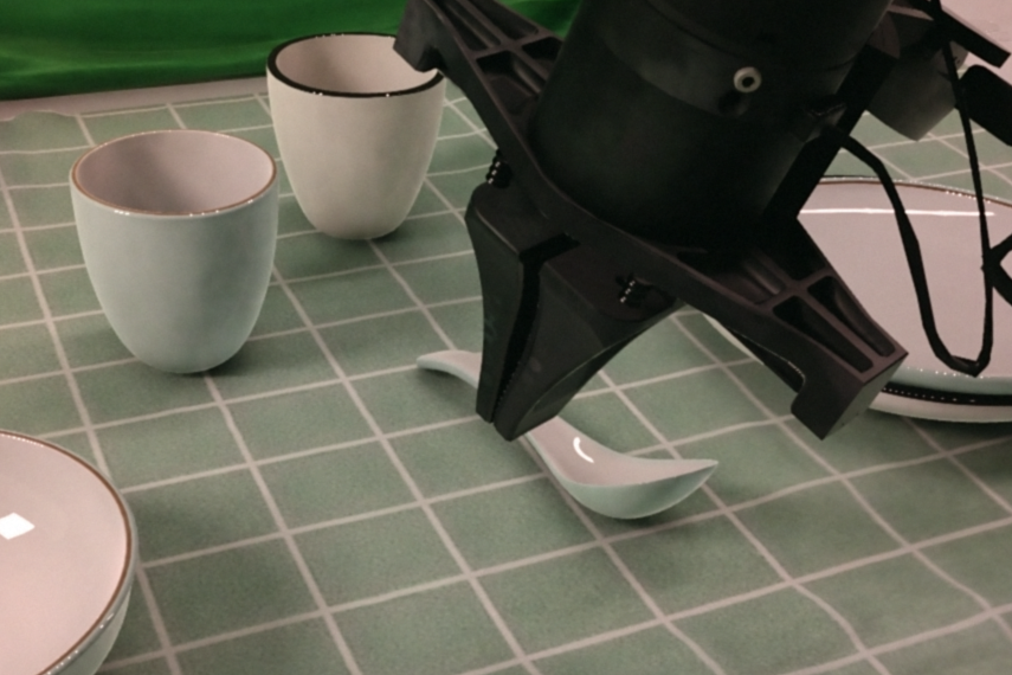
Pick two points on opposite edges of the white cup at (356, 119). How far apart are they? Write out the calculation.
Physical span ≈ 9.3 cm
Edge pixels: (356, 32), (356, 238)
Span in the image = 238 − 32 = 206 px
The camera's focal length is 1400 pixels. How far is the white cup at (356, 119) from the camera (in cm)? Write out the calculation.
Distance from the camera = focal length × physical span ÷ span in the image = 1400 × 9.3 ÷ 206 = 63.2 cm
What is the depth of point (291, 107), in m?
0.57
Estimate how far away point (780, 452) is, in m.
0.50
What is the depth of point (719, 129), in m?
0.28
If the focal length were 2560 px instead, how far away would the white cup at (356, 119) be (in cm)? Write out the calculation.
Distance from the camera = focal length × physical span ÷ span in the image = 2560 × 9.3 ÷ 206 = 115.6 cm
